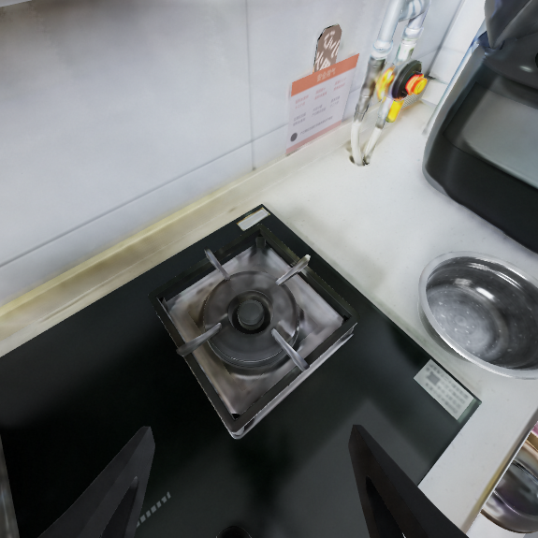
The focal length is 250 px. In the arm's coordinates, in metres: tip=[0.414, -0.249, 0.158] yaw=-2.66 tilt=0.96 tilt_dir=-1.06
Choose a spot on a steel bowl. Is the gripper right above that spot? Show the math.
Steel bowl: at (478, 313)
Where the gripper would land: (258, 422)
Gap right in the image ≈ 0.338 m
Gap up in the image ≈ 0.143 m
Image right, in the arm's axes = (cos(yaw), sin(yaw)) = (cos(-2.66), sin(-2.66)) = (-0.886, -0.463)
Image up, in the arm's axes = (-sin(yaw), cos(yaw)) = (0.463, -0.886)
Move = gap right * image right + gap up * image up = 0.338 * (-0.886, -0.463) + 0.143 * (0.463, -0.886) = (-0.233, -0.283) m
Goal = tip + move = (0.414, -0.249) + (-0.233, -0.283) = (0.181, -0.532) m
Distance to move = sqrt((-0.233)^2 + (-0.283)^2) = 0.367 m
Lined up (within 0.02 m)? 0.367 >= 0.02, so no
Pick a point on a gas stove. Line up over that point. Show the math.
Gas stove: at (158, 300)
Where the gripper would land: (258, 422)
Gap right in the image ≈ -0.134 m
Gap up in the image ≈ 0.141 m
Image right, in the arm's axes = (cos(yaw), sin(yaw)) = (cos(-2.66), sin(-2.66)) = (-0.886, -0.463)
Image up, in the arm's axes = (-sin(yaw), cos(yaw)) = (0.463, -0.886)
Move = gap right * image right + gap up * image up = -0.134 * (-0.886, -0.463) + 0.141 * (0.463, -0.886) = (0.184, -0.063) m
Goal = tip + move = (0.414, -0.249) + (0.184, -0.063) = (0.598, -0.312) m
Distance to move = sqrt(0.184^2 + (-0.063)^2) = 0.194 m
Lined up already (within 0.02 m)? 0.194 >= 0.02, so no
